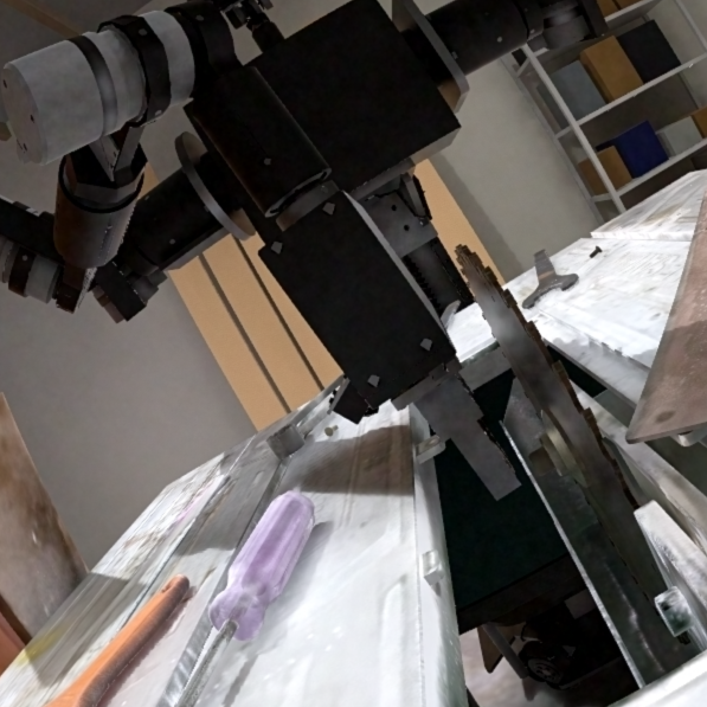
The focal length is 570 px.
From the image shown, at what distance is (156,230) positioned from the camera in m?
0.829

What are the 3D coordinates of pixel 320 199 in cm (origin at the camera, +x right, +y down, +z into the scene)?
(-1.7, -7.7, 27.6)

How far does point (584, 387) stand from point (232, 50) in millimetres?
509

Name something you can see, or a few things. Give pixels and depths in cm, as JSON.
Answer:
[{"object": "wooden plank", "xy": [8, 531], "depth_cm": 39.8}, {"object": "purple handled screwdriver", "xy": [277, 538], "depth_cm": 25.0}, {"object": "dark circular saw blade", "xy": [570, 406], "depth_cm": 21.1}]

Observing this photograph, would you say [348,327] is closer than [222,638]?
No

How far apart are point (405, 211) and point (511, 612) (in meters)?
0.700

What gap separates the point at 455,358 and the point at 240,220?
26.41 inches

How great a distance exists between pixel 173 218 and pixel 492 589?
0.696 meters

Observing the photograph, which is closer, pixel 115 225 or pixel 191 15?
pixel 191 15

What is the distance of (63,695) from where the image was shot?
0.217 meters

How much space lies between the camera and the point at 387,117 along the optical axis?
75.0 cm

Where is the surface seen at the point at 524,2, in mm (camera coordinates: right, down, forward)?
(254, -535, 722)

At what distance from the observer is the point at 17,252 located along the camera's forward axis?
18.79 inches

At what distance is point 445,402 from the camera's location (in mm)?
286

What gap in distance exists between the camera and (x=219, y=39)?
0.262 m

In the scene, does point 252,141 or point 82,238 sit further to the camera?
point 82,238

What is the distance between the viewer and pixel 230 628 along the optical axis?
0.665 ft

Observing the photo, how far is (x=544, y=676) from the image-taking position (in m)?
0.924
